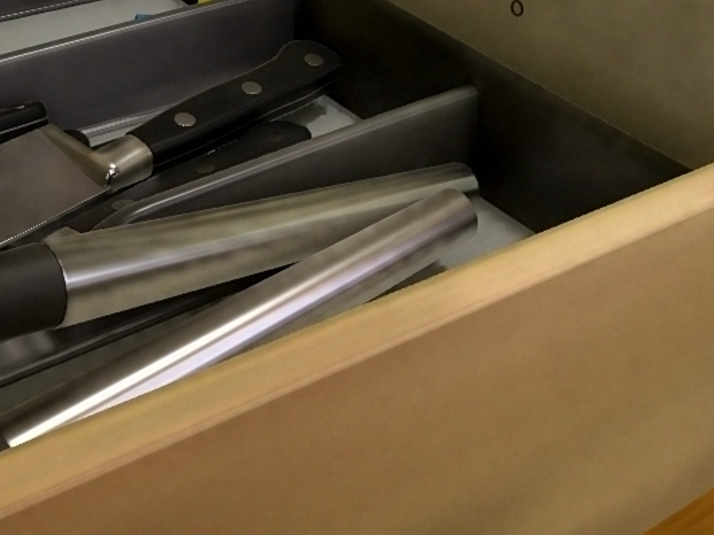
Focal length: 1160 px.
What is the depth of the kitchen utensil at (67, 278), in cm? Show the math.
Real span ≈ 2.1 cm
Edge pixels: (57, 238), (78, 322)
Span in the image = sqrt((78 - 57)^2 + (322 - 238)^2) = 87 px
Distance from the camera = focal length * real span / span in the image = 1160 * 2.1 / 87 = 28.0 cm
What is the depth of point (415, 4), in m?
0.463
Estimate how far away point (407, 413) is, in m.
0.208
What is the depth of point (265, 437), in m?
0.187
